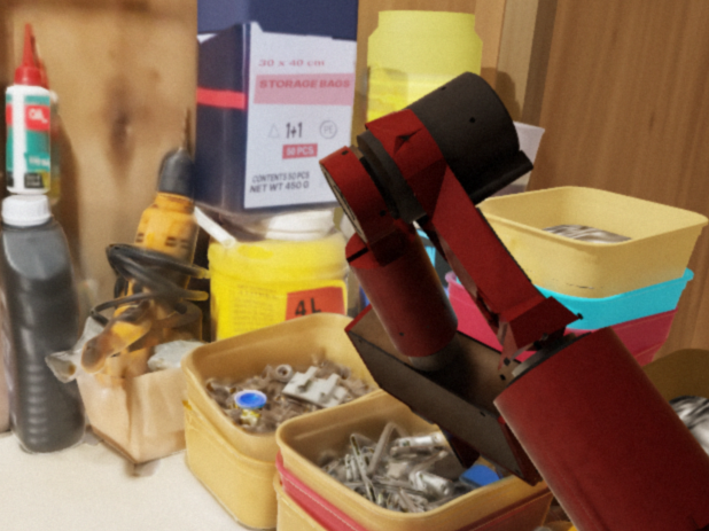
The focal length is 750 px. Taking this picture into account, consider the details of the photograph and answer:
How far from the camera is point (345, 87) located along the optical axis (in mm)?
838

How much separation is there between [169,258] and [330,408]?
258 mm

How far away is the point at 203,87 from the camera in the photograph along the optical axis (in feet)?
2.664

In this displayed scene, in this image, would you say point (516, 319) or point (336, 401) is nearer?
point (516, 319)

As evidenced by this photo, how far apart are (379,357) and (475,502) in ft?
0.396

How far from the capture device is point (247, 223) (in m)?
0.825

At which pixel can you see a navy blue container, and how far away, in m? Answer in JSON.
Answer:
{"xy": [258, 115], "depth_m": 0.776}

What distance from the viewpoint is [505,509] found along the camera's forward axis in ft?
1.801

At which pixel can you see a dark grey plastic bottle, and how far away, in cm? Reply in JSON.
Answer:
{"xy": [29, 281], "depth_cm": 70.3}

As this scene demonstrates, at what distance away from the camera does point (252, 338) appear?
2.491ft

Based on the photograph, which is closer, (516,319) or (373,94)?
(516,319)

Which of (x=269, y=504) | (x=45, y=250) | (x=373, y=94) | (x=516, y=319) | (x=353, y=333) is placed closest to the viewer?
(x=516, y=319)

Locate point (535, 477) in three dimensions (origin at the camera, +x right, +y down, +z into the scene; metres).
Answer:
(0.118, 0.139, 0.500)

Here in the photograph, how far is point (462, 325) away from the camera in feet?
2.259

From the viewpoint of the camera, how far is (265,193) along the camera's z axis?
79.9 centimetres

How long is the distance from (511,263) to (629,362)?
7.6cm

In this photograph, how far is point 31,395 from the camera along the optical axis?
2.318 feet

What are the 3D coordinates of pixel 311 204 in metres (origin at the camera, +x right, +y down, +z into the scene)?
(-0.048, -0.068, 0.841)

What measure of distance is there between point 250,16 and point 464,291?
1.133 feet
